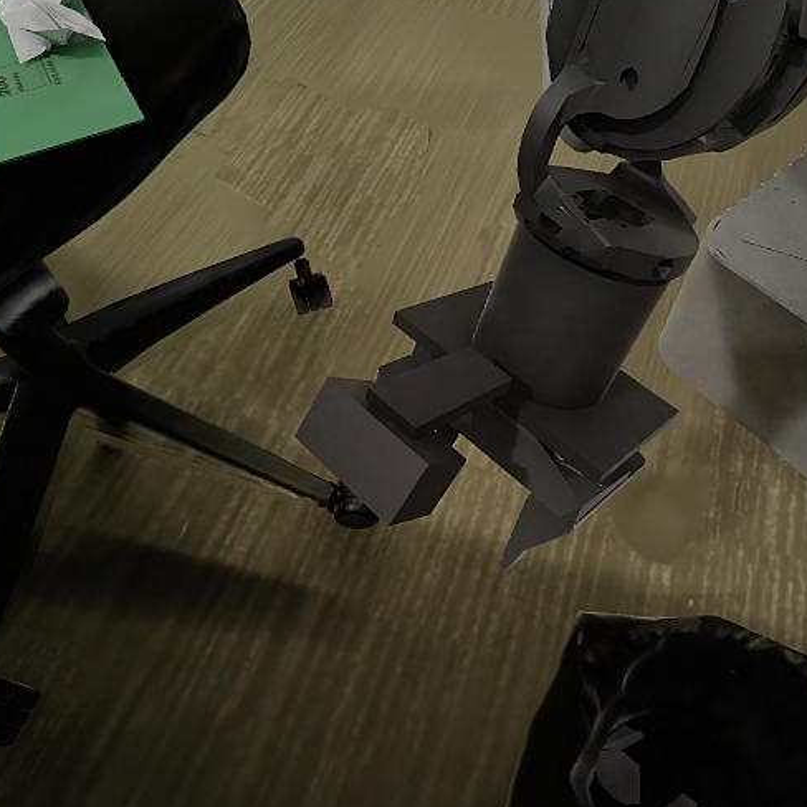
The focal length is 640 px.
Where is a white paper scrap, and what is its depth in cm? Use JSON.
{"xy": [625, 789], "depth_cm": 58.6}
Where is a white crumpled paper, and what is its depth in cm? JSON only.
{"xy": [15, 15], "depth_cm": 37.4}
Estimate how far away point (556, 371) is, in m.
0.22
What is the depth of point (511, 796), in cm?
44.2
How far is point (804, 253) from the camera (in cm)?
66.7
